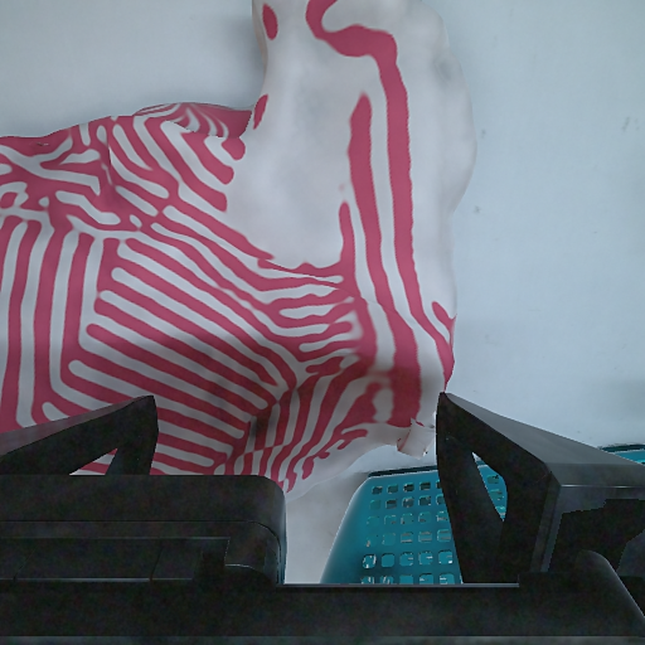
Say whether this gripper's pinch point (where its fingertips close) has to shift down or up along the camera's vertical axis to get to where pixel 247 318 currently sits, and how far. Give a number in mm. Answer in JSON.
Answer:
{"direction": "up", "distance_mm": 32}

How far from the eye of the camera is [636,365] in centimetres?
26.5

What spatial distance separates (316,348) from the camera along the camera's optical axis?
0.675 ft

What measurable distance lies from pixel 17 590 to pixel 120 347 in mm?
125

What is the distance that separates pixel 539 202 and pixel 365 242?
9.6cm

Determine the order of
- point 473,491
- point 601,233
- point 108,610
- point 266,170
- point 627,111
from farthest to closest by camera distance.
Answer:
point 601,233 > point 627,111 > point 266,170 > point 473,491 > point 108,610

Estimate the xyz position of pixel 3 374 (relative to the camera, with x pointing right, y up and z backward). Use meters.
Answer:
(-0.116, -0.019, -0.179)

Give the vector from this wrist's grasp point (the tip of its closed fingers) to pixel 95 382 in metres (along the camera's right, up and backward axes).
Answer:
(-0.072, 0.009, -0.015)

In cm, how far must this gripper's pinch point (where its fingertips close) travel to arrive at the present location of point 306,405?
8.0

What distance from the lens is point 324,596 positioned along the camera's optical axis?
0.06m

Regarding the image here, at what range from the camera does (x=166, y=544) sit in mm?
70

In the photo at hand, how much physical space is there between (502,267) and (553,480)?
0.546ft

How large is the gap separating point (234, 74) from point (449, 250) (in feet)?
0.35

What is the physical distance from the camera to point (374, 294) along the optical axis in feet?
0.57

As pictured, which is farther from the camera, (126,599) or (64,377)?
(64,377)

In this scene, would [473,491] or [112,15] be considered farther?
[112,15]

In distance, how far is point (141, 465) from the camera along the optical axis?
0.489 feet

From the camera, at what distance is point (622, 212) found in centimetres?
21.2

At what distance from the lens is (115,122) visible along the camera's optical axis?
179mm

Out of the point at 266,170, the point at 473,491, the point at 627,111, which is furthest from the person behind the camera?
the point at 627,111

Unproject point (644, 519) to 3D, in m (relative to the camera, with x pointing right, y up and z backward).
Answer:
(0.055, -0.034, -0.085)

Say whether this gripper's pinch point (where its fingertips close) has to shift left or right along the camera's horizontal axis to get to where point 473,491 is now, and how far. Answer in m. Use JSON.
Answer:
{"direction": "right", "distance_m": 0.051}

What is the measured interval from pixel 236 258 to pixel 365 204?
0.06 metres

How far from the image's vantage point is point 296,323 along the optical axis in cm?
20.0

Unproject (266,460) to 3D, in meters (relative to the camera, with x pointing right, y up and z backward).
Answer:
(-0.028, -0.069, -0.247)

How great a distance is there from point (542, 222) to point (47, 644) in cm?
22.2

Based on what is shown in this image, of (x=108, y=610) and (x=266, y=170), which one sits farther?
(x=266, y=170)
